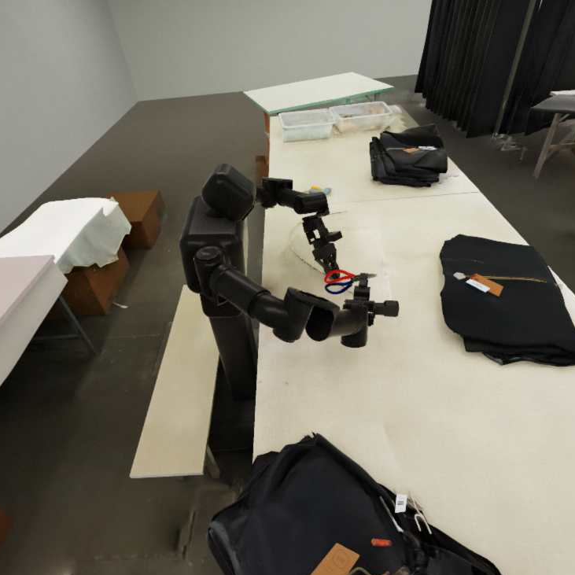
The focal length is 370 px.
<question>Find the distance between the white basket at 296,134 and the folded black garment at 289,526.</question>
<answer>I'd say 2.63 m.</answer>
<question>Which is at less depth: the point at 340,271 or the folded black garment at 289,526?</question>
<answer>The folded black garment at 289,526 is closer.</answer>
<question>What distance is the white basket at 296,134 from the camera at?</question>
<answer>Roughly 2.83 m from the viewpoint.</answer>
<question>The point at 340,271 is how far from the cream bench at 182,399?</question>
<answer>Roughly 0.86 m in a straight line.</answer>
<question>So how far away from us is the point at 215,292 in this picture?</question>
<answer>1.03 m from the camera.</answer>
<question>Which one is less deep in the scene, the folded dark garment at 517,277 or the point at 86,312?</question>
<answer>I'd say the folded dark garment at 517,277.</answer>
<question>closer one? the point at 435,560 / the cream bench at 182,399</question>
<answer>It looks like the point at 435,560 is nearer.</answer>
<question>How distant is the folded dark garment at 517,277 from the point at 197,459?</question>
<answer>About 1.39 m, straight-line.</answer>
